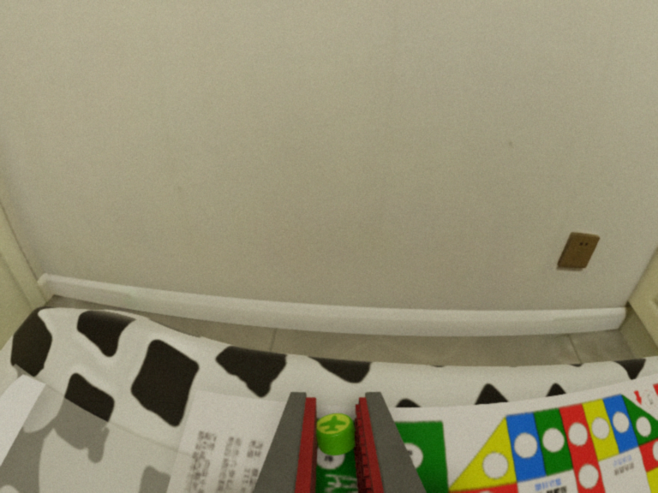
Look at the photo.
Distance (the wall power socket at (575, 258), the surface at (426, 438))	745 millimeters
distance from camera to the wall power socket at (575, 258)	627 millimeters
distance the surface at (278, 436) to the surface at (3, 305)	1108 millimeters
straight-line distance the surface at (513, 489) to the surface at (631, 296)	1009 millimeters
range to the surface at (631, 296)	687 millimeters
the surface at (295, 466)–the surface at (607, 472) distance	125 millimeters
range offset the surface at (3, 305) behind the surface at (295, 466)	586 millimeters
